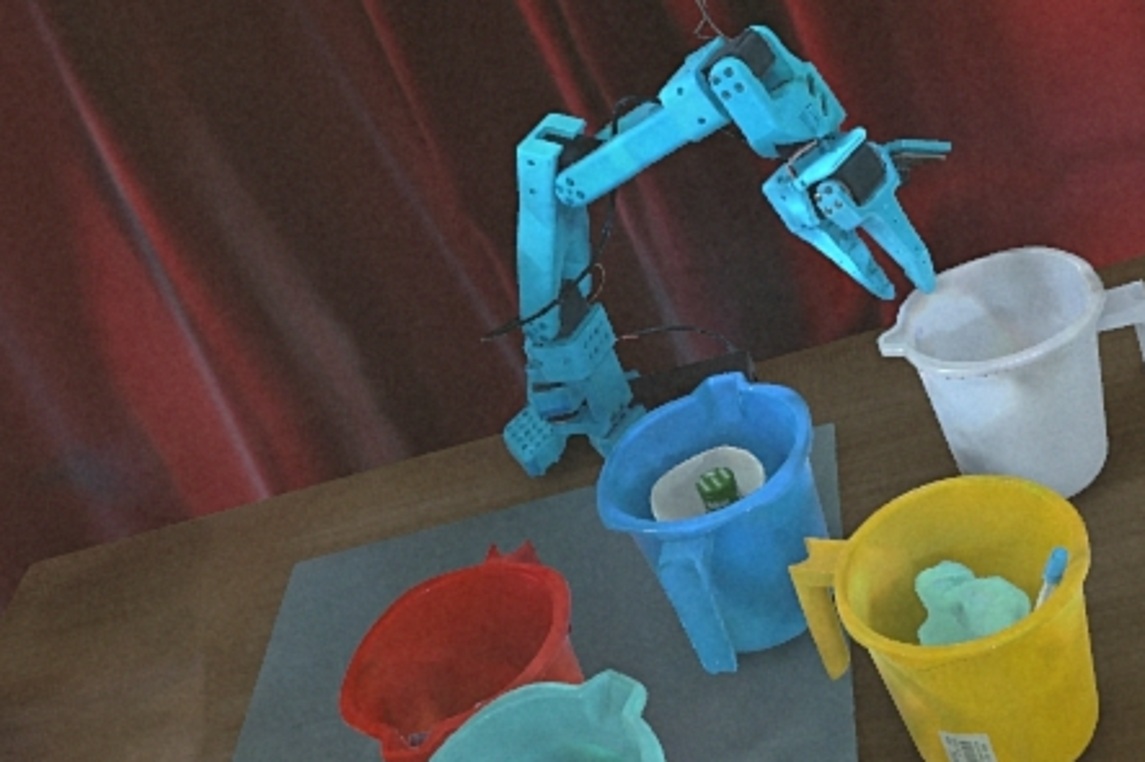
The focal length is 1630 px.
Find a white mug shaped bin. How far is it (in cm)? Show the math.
Pixel: (996, 388)
Edge pixels: (941, 428), (1144, 293)
Size in the image = √((1144 - 941)² + (428 - 293)²) = 244 px
Physical size ≈ 14.1 cm
Distance from the camera = focal length × physical size / size in the image = 1630 × 14.1 / 244 = 94.2 cm
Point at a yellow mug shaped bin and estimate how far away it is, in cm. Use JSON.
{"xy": [996, 742], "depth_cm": 78.0}
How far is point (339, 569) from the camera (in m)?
1.153
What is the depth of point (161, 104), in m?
1.385
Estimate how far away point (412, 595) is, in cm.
89.6
